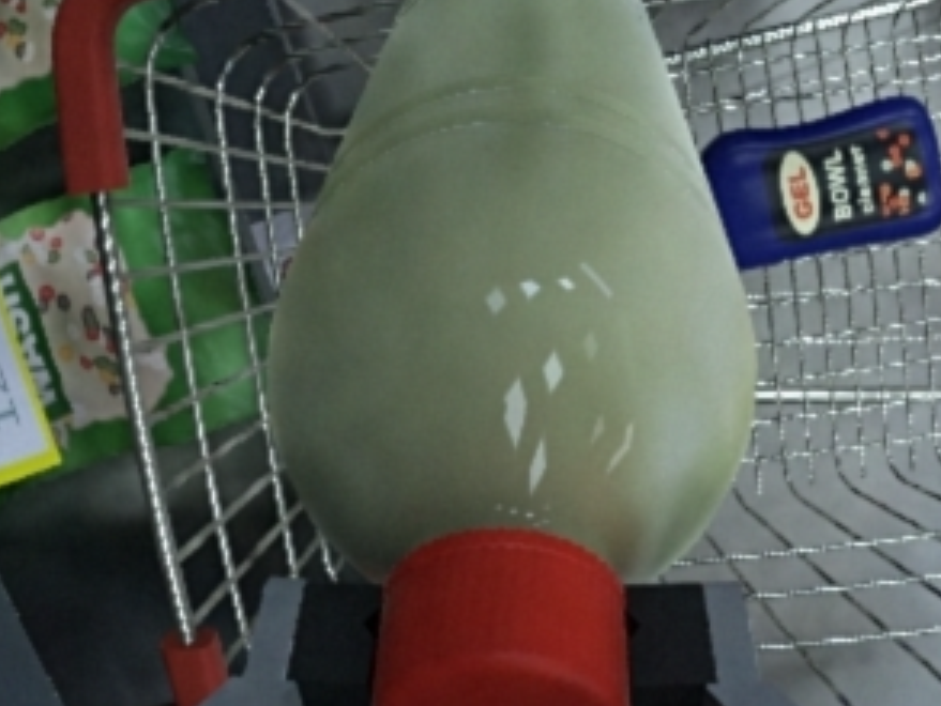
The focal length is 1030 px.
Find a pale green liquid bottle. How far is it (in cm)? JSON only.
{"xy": [544, 328], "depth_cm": 12.7}
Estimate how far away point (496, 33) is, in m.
0.199
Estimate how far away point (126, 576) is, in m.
0.589
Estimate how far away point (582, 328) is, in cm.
12.8
